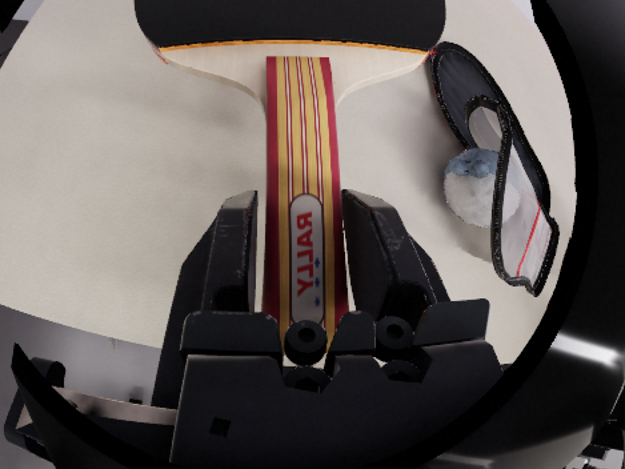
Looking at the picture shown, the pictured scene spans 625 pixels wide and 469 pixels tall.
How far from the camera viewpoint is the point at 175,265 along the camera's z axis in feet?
0.618

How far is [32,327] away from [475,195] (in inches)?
42.01

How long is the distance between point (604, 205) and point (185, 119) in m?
0.227

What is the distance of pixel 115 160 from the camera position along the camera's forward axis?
0.177m

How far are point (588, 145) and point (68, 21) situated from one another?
0.972 ft

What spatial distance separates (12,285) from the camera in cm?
13.8

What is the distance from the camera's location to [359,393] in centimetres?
2.8

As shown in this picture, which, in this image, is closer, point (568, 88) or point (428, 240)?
point (568, 88)

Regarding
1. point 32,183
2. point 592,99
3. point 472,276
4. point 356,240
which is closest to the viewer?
point 592,99

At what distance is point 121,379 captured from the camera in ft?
2.536

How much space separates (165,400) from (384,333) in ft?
0.120

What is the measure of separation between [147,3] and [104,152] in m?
0.109

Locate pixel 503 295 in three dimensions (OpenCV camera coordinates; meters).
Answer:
(0.227, 0.072, 0.339)

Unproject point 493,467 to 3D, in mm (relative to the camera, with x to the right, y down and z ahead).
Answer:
(11, 14, 14)

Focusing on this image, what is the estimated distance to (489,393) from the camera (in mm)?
14

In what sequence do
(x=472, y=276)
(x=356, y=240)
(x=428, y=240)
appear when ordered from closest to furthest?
(x=356, y=240)
(x=428, y=240)
(x=472, y=276)

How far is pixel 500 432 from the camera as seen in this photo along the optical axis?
0.043 feet

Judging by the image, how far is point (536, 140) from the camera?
443 mm

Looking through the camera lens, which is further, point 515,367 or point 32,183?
point 32,183

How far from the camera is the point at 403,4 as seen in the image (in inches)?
4.41

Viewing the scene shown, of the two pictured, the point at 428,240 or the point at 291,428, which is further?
the point at 428,240

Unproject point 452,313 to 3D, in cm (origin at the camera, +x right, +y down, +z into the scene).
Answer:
(1.9, 1.1, 4.1)

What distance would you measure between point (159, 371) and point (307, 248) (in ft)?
0.174
